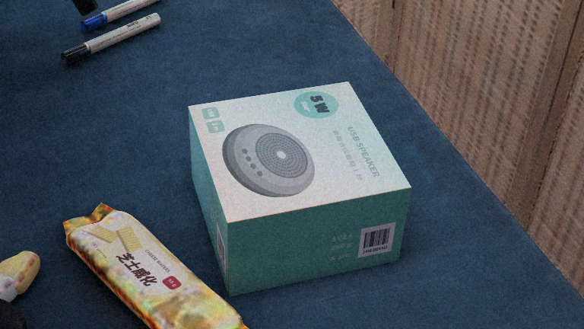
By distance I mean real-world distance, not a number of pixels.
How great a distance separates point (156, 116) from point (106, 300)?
0.265 metres

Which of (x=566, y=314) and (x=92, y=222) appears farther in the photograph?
(x=92, y=222)

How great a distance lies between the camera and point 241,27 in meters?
1.080

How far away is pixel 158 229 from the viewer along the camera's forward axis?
796 millimetres

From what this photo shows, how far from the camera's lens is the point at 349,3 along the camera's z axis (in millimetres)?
1758

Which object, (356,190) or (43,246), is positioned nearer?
(356,190)

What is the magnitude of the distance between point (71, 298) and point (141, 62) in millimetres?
370

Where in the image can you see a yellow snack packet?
[183,292]

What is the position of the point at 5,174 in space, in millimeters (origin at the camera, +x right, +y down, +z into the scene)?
(-292, 10, 850)

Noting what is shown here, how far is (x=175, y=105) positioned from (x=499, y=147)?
0.719 metres

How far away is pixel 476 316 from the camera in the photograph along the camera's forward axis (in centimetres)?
72.6

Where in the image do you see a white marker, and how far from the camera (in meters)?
(134, 27), 1.047 meters

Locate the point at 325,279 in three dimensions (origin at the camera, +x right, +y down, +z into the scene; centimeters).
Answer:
(3.0, 10.4, 75.4)

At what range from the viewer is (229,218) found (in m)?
0.677

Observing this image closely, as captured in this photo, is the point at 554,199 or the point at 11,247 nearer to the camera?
the point at 11,247

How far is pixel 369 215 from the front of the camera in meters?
0.719

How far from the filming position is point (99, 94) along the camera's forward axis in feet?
3.149

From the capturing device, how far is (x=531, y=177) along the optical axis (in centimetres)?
138.6

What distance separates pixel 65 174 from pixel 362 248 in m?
0.321
